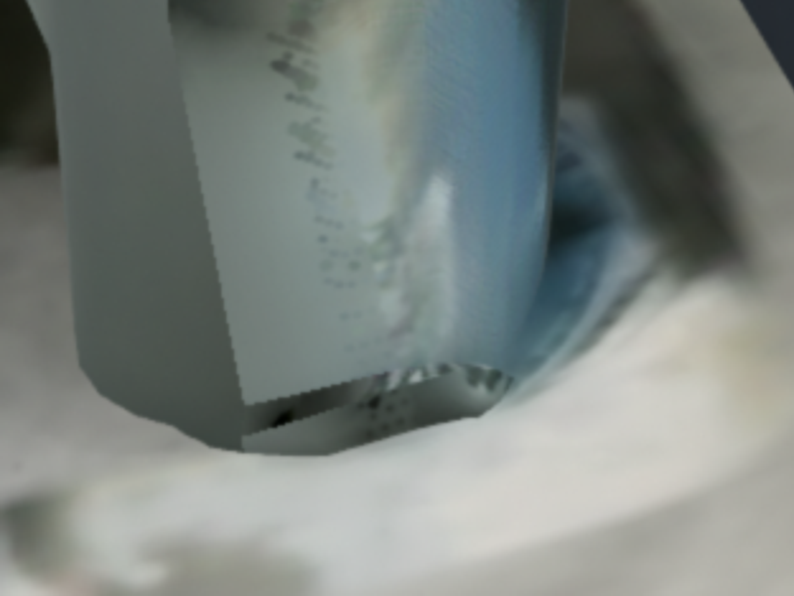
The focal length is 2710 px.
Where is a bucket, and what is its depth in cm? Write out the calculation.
Position in the image: (268, 283)
Edges: (59, 150), (564, 60)
Apparent size = sqrt((564 - 59)^2 + (150 - 60)^2) = 513 px
Physical size ≈ 16.0 cm
Distance from the camera = focal length * physical size / apparent size = 2710 * 16.0 / 513 = 84.5 cm
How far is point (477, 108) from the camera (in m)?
0.826
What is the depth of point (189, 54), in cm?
78.4
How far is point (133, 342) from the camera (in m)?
0.865
